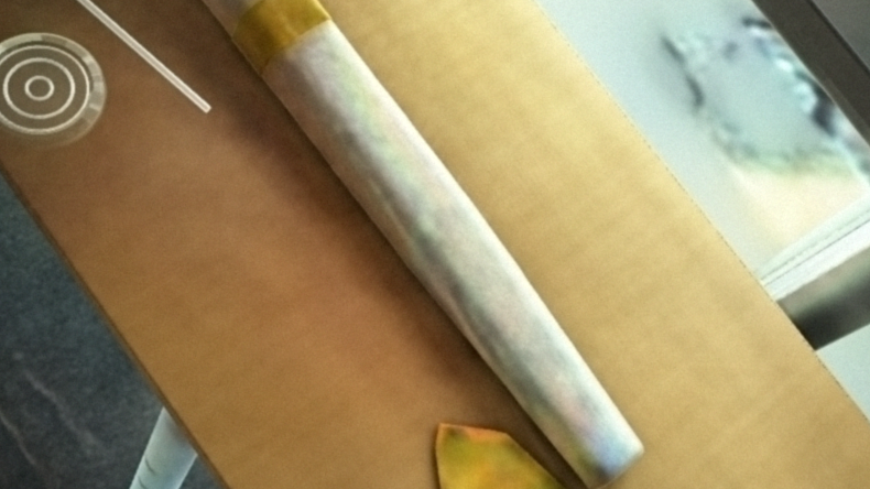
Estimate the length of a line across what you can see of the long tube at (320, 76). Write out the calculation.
Physical size: about 7.2 cm
Edge pixels: (284, 105), (355, 50)
Size in the image = sqrt((355 - 284)^2 + (105 - 50)^2) = 90 px
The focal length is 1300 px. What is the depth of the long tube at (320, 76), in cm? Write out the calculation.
Depth = focal length * physical size / size in the image = 1300 * 7.2 / 90 = 104.0 cm
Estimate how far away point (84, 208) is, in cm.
97.0
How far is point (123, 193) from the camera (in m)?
0.984
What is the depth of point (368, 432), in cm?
97.0
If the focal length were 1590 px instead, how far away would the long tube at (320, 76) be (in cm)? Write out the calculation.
Depth = focal length * physical size / size in the image = 1590 * 7.2 / 90 = 127.2 cm
